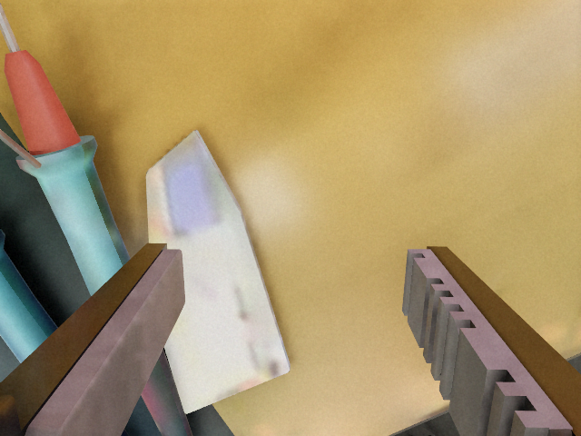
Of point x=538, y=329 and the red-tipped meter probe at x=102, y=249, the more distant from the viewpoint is point x=538, y=329.
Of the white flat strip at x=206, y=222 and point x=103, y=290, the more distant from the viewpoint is the white flat strip at x=206, y=222.
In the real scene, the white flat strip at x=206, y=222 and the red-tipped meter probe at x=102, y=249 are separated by 1.0 inches, point to point.
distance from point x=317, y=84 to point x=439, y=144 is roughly 1.3 inches
